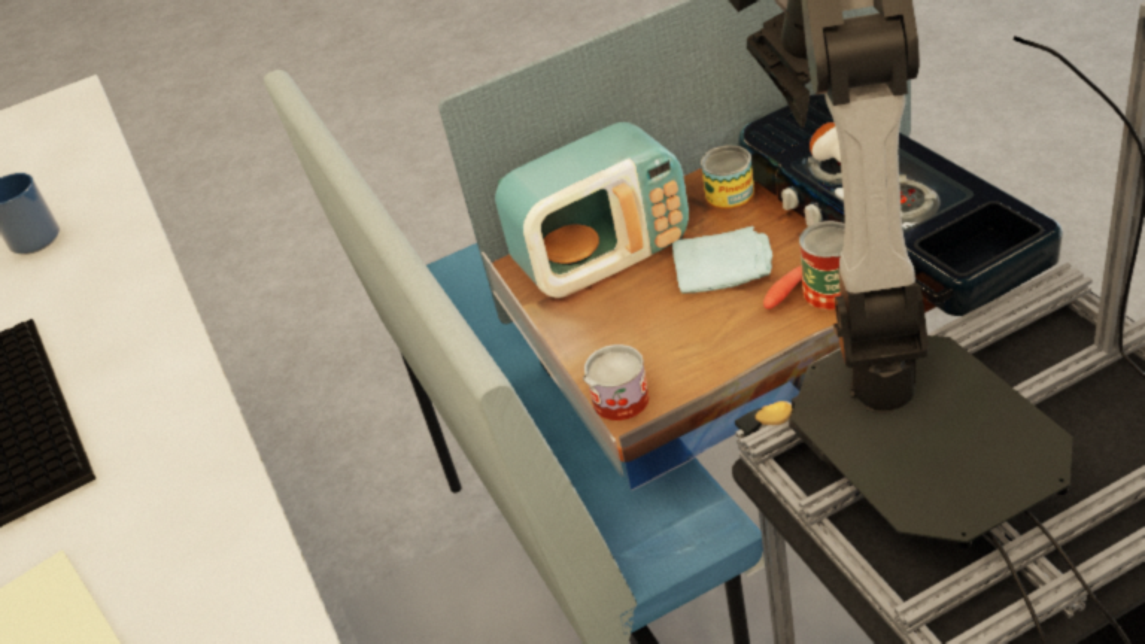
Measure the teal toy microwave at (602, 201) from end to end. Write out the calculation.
Actual size ≈ 24.2 cm
Edge pixels: (508, 249), (679, 164)
Size in the image = √((679 - 508)² + (249 - 164)²) = 191 px
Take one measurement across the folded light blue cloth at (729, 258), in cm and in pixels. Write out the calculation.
Actual size ≈ 12.5 cm
Edge pixels: (675, 269), (771, 251)
Size in the image = √((771 - 675)² + (269 - 251)²) = 98 px
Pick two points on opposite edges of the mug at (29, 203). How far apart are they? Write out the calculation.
Actual size ≈ 11.4 cm
Edge pixels: (29, 174), (29, 253)
Size in the image = 253 - 174 = 79 px
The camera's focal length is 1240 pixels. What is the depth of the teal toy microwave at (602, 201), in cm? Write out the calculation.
Depth = focal length × actual size / size in the image = 1240 × 24.2 / 191 = 157.1 cm
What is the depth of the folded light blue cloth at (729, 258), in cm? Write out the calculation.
Depth = focal length × actual size / size in the image = 1240 × 12.5 / 98 = 158.2 cm
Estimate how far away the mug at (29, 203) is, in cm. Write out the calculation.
Depth = focal length × actual size / size in the image = 1240 × 11.4 / 79 = 178.9 cm
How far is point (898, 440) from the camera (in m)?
1.229
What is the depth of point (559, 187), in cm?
150.7
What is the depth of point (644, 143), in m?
1.545
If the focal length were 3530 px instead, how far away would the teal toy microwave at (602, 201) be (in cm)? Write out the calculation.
Depth = focal length × actual size / size in the image = 3530 × 24.2 / 191 = 447.3 cm
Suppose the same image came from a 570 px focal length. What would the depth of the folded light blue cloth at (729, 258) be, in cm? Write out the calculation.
Depth = focal length × actual size / size in the image = 570 × 12.5 / 98 = 72.7 cm
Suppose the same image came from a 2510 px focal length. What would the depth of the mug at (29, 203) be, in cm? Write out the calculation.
Depth = focal length × actual size / size in the image = 2510 × 11.4 / 79 = 362.2 cm
